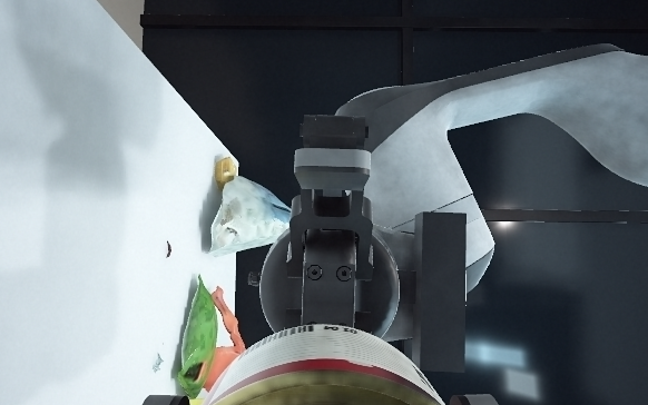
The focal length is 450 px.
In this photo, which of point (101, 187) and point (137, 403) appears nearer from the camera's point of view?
point (101, 187)

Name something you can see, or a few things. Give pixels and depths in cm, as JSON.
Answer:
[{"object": "green packet", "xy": [204, 345], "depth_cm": 71.6}, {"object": "bag", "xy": [262, 225], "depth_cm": 90.1}]

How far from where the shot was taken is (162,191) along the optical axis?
62.9 cm

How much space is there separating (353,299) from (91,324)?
0.354 metres

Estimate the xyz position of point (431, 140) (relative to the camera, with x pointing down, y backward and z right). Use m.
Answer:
(-0.048, -0.349, 0.083)

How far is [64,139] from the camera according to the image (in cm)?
38.4

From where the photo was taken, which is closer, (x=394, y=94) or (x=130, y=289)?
(x=394, y=94)

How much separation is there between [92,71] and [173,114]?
0.794 feet

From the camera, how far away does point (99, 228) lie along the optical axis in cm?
44.8

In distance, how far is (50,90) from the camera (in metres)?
0.365

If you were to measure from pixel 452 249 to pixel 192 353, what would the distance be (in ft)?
1.818

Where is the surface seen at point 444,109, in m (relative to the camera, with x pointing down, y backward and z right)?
(-0.074, -0.360, 0.096)

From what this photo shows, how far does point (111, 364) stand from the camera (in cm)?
47.5

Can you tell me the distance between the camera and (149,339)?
0.584 meters

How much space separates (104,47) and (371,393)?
1.622 feet

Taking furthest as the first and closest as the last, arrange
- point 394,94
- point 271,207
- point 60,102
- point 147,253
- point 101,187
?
point 271,207
point 147,253
point 101,187
point 60,102
point 394,94

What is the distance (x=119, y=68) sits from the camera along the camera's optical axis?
493 millimetres

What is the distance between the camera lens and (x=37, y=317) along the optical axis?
0.347 m
